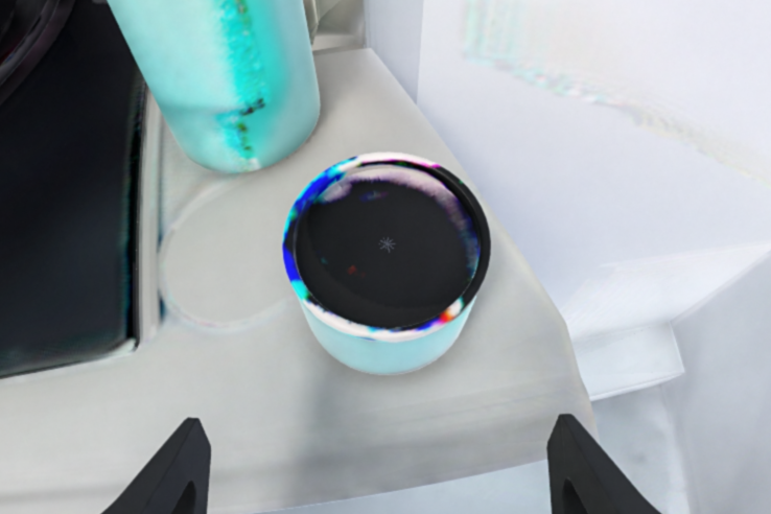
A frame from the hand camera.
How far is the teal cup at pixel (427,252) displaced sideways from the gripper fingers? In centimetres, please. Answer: 1.5 to the right
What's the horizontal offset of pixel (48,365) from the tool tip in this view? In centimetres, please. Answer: 13.8 to the left
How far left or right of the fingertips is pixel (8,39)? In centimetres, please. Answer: 24.1 to the left
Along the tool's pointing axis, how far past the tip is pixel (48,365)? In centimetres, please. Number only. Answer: 5.6
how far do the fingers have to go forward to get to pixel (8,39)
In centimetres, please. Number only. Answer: 24.0
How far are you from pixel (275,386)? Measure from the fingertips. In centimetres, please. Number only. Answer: 8.0
